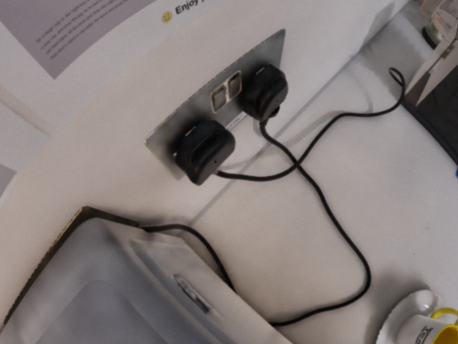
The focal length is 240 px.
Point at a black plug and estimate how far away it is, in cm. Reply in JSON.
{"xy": [207, 156], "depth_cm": 17.6}
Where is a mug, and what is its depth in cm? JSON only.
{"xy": [414, 341], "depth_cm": 24.6}
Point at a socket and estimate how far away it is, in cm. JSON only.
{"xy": [177, 122], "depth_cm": 15.1}
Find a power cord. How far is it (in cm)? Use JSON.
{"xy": [403, 84], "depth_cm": 32.0}
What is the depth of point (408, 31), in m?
0.482
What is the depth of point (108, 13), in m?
0.061
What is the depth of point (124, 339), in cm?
10.3
